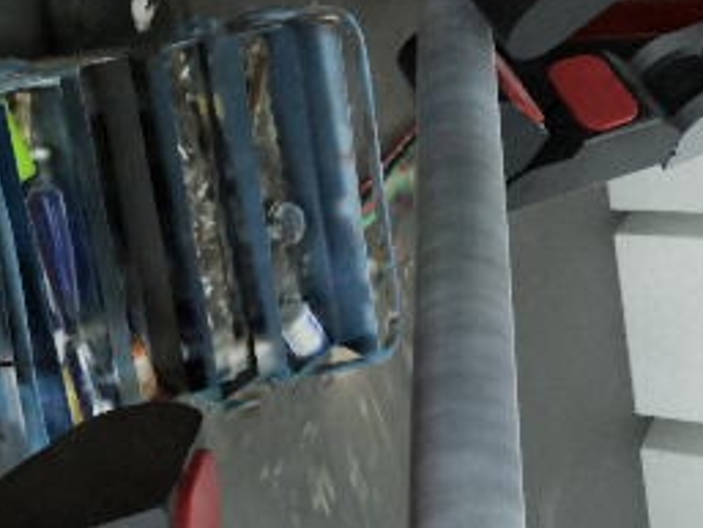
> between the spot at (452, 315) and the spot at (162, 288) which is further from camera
The spot at (162, 288)
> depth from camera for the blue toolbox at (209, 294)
1.200 m
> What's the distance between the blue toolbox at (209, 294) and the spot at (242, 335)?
0.076 m
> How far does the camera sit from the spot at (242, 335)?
1.244 m
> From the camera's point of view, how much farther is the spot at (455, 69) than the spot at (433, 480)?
0.070 m
